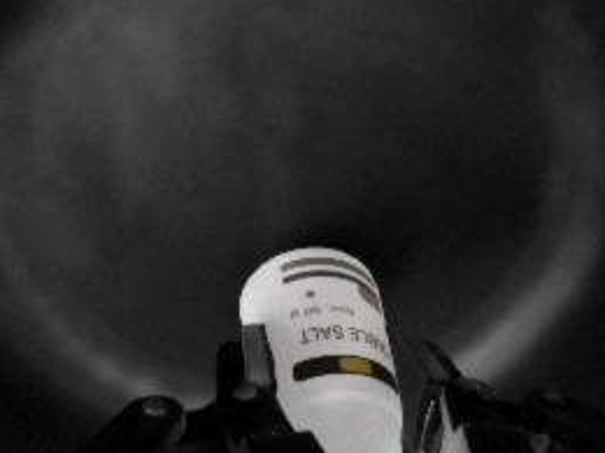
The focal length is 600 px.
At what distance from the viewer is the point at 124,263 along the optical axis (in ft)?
0.63

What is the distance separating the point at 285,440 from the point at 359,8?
11.2 cm

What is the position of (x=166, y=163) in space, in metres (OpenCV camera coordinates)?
(-0.040, -0.019, 0.174)

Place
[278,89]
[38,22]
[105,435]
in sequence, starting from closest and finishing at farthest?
[105,435], [38,22], [278,89]

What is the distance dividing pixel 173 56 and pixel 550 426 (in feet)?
0.42

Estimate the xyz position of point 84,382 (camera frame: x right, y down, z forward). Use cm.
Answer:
(-8.2, 5.9, 21.3)

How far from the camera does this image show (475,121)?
6.97 inches

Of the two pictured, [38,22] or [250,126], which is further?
[250,126]

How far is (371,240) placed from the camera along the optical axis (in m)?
0.20

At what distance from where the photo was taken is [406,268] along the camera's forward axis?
20.6 cm

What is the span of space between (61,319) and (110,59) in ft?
0.33

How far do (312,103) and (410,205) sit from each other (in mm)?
48

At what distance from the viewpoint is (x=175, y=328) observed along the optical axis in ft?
0.69

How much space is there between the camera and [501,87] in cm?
17.1

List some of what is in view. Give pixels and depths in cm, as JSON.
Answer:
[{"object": "white bottle", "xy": [294, 305], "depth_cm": 15.8}]

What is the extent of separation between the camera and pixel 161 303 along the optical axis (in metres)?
0.20

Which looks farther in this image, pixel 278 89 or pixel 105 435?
pixel 278 89

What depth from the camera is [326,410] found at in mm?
134
